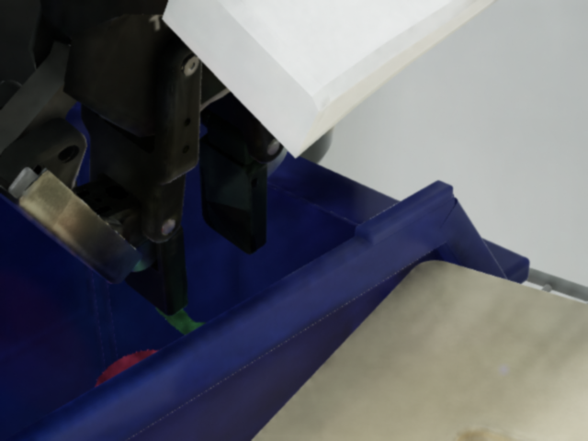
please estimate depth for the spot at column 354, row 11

About 26.6 cm

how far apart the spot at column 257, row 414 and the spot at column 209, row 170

About 7.4 cm

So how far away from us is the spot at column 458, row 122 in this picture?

About 128.9 cm

